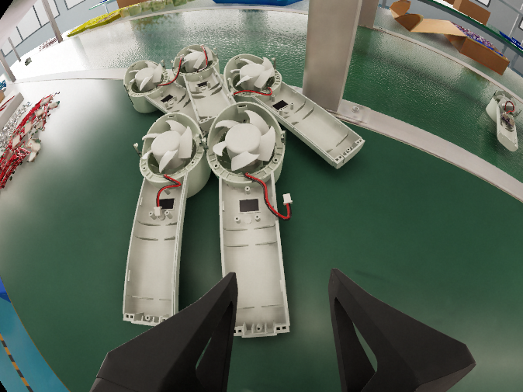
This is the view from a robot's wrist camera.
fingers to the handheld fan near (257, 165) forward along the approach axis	107 millimetres
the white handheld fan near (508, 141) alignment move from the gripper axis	right 335 millimetres, up 69 millimetres
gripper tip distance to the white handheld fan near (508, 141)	373 millimetres
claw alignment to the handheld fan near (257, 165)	left 21 millimetres, up 29 millimetres
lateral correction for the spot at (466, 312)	right
